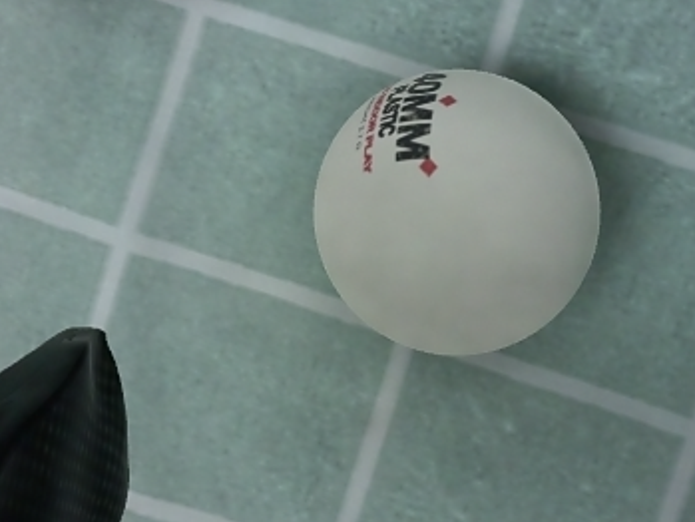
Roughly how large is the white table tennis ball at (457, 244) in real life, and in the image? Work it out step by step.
Real span ≈ 3.8 cm
Endpoints: (457, 69), (457, 354)
Span in pixels = 354 - 69 = 285 px
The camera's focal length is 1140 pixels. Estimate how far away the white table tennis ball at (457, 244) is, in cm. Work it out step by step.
Depth = focal length · real span / span in pixels = 1140 · 3.8 / 285 = 15.2 cm
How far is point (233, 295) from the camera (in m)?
0.184
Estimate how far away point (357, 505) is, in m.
0.184
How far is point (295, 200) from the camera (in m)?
0.183
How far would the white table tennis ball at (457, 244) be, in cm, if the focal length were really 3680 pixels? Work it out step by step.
Depth = focal length · real span / span in pixels = 3680 · 3.8 / 285 = 49.1 cm
